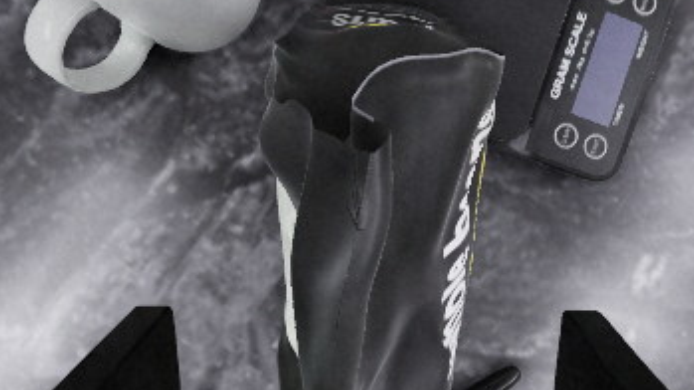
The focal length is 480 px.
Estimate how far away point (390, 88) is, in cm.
9.7
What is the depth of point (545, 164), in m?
0.280
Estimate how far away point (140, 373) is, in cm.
8.2
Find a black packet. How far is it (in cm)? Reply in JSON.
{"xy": [380, 245], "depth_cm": 5.8}
